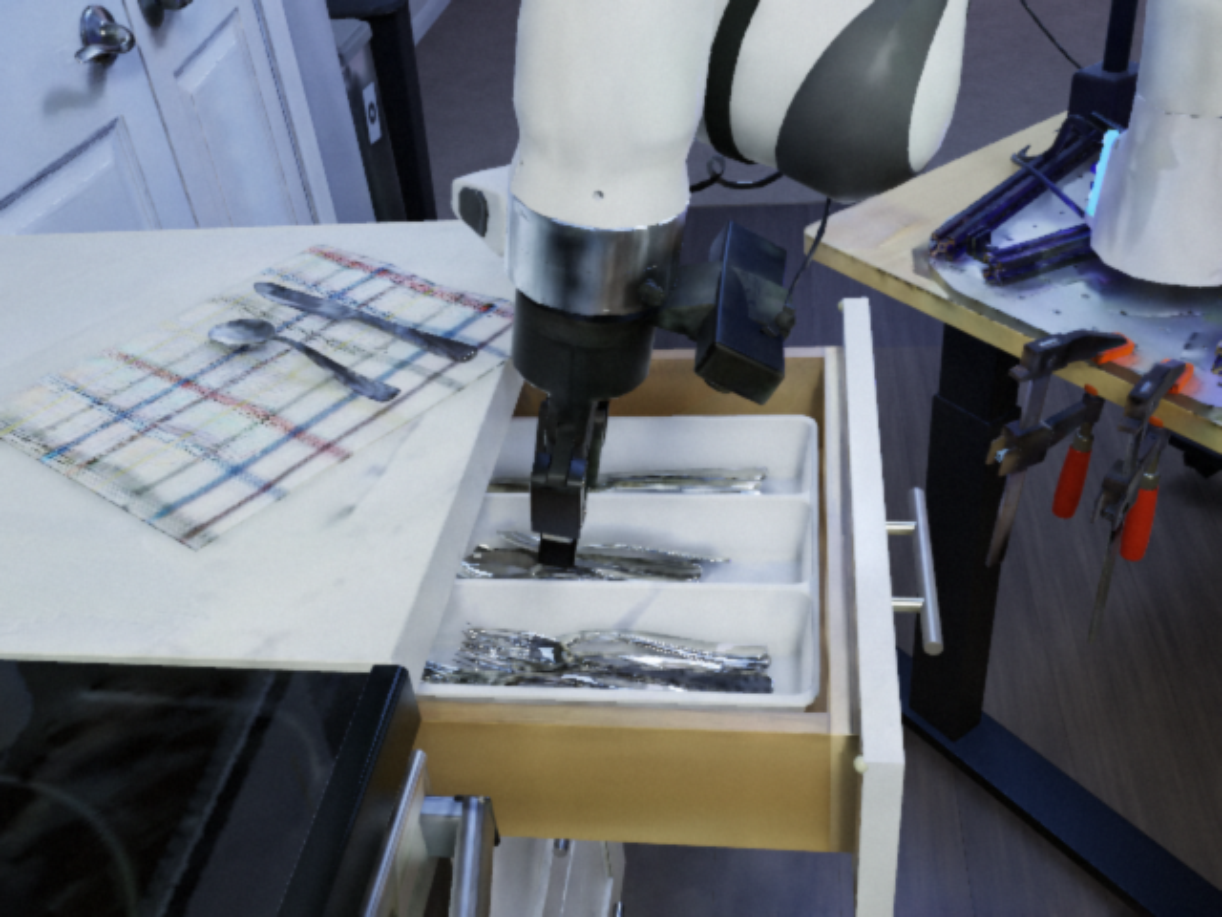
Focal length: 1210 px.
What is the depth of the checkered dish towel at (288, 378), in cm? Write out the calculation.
Physical size ≈ 28.8 cm
Opposite edges: (78, 484), (466, 290)
Size in the image = √((466 − 78)² + (484 − 290)²) = 434 px
Depth = focal length × physical size ÷ size in the image = 1210 × 28.8 ÷ 434 = 80.3 cm
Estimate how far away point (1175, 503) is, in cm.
199.1
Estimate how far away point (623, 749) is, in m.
0.647
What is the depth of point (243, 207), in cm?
180.4
